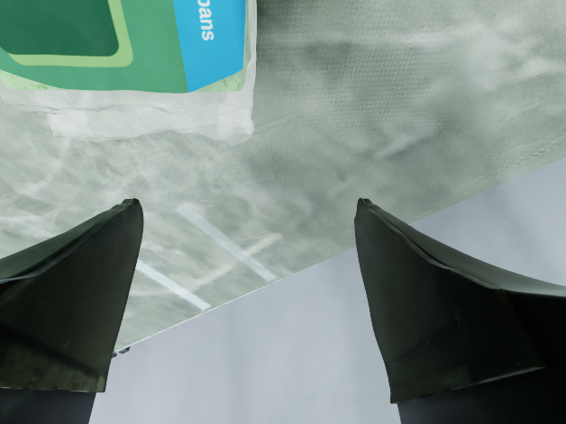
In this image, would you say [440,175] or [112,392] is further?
[112,392]

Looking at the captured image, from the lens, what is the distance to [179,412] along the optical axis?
320 millimetres

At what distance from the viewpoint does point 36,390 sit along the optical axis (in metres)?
0.087

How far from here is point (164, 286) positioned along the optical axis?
27.9 cm

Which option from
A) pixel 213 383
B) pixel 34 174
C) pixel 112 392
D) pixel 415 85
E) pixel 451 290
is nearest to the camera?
pixel 451 290

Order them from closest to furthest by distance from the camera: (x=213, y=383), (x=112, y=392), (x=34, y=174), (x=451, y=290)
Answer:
1. (x=451, y=290)
2. (x=34, y=174)
3. (x=213, y=383)
4. (x=112, y=392)

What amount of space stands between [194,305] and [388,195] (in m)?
0.172

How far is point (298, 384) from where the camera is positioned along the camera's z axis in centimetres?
26.8

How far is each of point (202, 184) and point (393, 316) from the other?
133 millimetres

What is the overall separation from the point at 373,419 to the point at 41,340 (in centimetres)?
20.0

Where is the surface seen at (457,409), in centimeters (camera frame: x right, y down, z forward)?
(3.8, 4.3, 8.4)

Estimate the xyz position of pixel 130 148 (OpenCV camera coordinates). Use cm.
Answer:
(-7.8, -3.3, 19.3)

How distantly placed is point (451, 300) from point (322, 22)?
12.1 cm

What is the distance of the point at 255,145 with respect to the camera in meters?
0.194

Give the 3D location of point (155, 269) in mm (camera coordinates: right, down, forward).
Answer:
(-89, 40, 265)

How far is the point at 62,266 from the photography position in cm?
9.1

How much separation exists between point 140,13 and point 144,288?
0.223 meters

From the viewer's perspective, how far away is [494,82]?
0.173m

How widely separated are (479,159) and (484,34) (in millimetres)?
68

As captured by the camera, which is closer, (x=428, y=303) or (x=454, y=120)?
(x=428, y=303)

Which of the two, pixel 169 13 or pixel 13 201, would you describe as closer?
pixel 169 13

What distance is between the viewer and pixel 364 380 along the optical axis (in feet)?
0.794

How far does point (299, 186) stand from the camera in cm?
21.4
